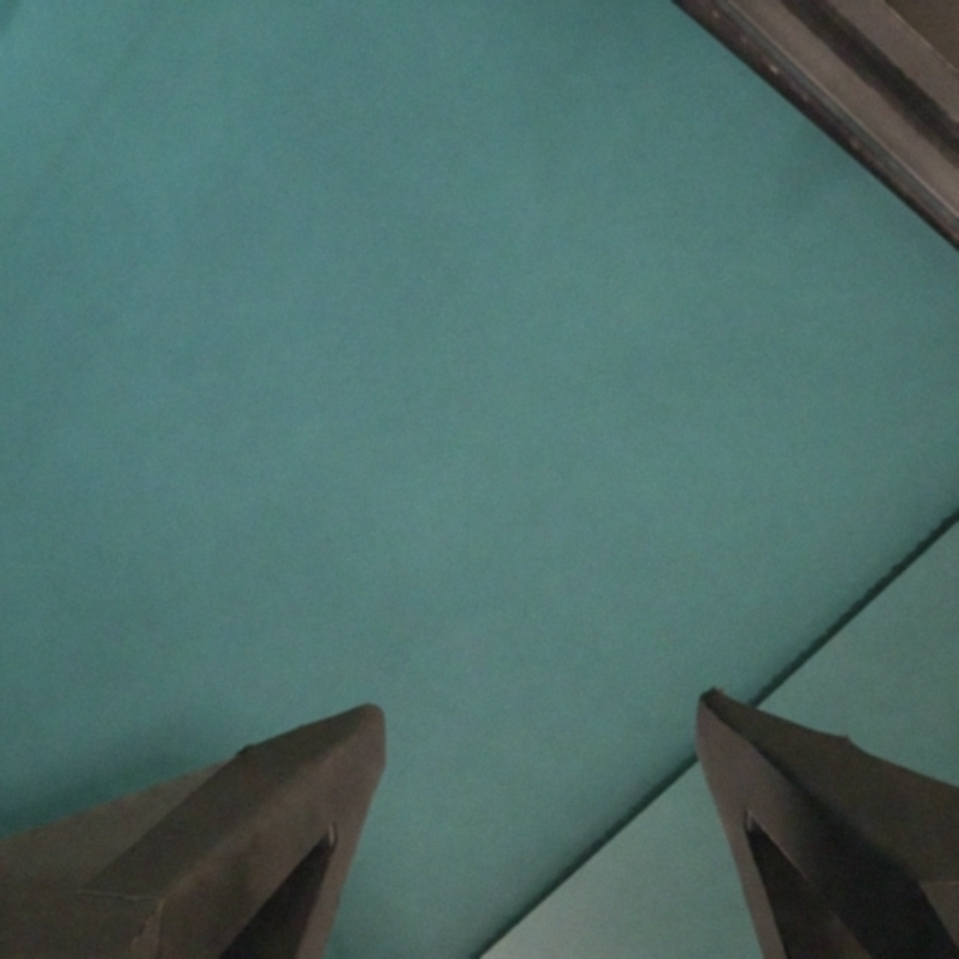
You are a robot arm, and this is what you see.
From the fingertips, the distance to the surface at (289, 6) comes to 0.176 m.
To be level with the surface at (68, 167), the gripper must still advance 0.123 m.
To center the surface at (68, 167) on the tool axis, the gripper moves 0.117 m to the left and 0.075 m up.
